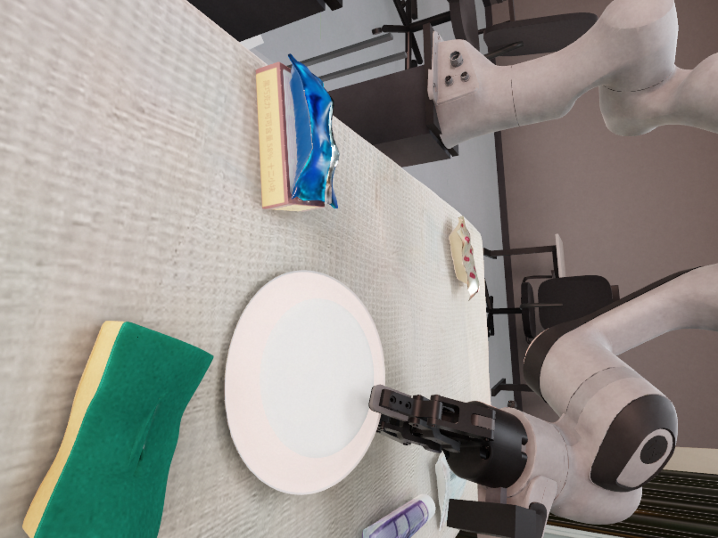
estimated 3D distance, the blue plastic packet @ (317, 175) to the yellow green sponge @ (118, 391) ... 0.217 m
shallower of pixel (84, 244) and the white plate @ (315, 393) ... Pixel (84, 244)
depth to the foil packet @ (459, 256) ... 0.843 m
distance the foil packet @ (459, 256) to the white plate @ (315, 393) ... 0.544 m
